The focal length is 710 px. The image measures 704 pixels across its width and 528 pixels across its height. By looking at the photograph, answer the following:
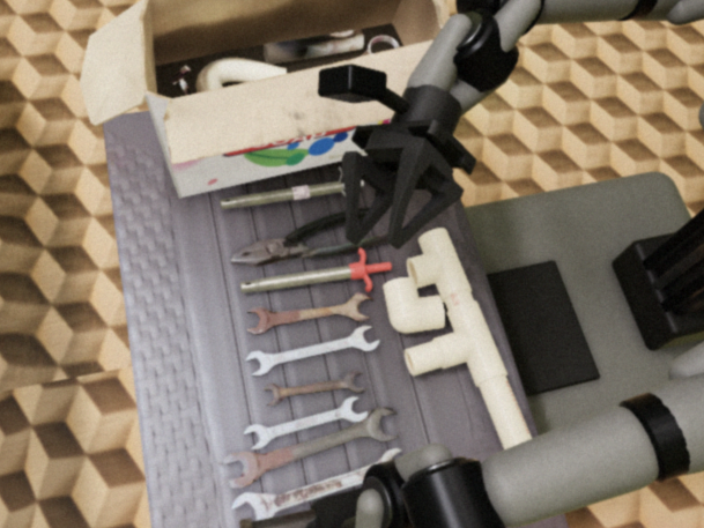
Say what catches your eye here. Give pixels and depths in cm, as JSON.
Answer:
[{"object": "cream pipe assembly", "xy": [497, 399], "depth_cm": 77.7}, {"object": "large rusty silver spanner", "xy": [261, 503], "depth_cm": 74.2}, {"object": "small silver spanner", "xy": [311, 421], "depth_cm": 77.9}, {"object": "small brown spanner", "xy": [335, 384], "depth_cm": 79.7}, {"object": "large brown grey spanner", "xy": [254, 460], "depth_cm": 75.7}, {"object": "grey pipe", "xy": [320, 46], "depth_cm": 85.2}]

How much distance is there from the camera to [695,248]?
37.82 inches

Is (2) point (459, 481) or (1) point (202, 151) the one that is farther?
(1) point (202, 151)

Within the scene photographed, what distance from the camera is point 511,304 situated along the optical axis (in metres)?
1.10

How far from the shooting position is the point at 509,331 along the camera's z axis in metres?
1.09

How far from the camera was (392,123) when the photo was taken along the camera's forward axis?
61.3cm

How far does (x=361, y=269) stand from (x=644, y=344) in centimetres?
53.1

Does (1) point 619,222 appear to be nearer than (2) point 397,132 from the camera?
No

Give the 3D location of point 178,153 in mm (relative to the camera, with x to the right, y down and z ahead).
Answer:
(-172, -110, 704)

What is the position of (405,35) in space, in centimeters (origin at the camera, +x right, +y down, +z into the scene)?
(6.6, -28.5, 87.7)

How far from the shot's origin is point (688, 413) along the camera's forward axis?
51.1 centimetres

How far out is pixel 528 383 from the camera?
1.06 metres

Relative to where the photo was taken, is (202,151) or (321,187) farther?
(321,187)

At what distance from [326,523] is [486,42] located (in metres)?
0.45

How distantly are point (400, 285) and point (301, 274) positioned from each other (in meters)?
0.12

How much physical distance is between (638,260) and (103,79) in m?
0.80

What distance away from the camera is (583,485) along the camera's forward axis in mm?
505

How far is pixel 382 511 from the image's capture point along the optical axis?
1.812 ft
